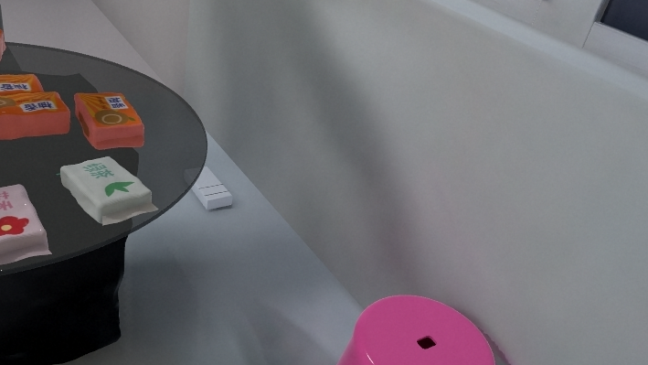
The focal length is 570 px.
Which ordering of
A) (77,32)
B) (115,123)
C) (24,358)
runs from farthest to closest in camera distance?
(77,32), (24,358), (115,123)

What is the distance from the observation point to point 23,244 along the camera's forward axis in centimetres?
53.6

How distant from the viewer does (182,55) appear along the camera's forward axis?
5.851 ft

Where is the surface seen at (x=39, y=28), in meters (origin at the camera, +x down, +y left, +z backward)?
(-0.575, 1.066, -2.149)

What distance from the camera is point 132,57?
6.857 feet

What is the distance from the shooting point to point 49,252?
0.55m

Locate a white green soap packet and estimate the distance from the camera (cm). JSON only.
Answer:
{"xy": [117, 195], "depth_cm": 61.5}

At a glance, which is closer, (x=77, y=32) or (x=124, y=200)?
(x=124, y=200)

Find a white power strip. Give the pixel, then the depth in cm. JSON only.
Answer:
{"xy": [210, 184], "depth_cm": 142.0}

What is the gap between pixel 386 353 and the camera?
802 mm

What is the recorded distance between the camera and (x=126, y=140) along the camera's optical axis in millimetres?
741

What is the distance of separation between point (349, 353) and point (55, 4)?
220.0cm

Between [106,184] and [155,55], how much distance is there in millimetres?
1462

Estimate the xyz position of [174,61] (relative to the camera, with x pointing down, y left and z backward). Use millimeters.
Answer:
(-388, 483, -1848)

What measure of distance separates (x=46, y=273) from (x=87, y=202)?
27.1 cm

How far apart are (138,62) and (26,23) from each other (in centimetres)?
50.2

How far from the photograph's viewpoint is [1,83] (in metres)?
0.76

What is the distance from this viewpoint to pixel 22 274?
0.79 metres

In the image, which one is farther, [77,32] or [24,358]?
[77,32]
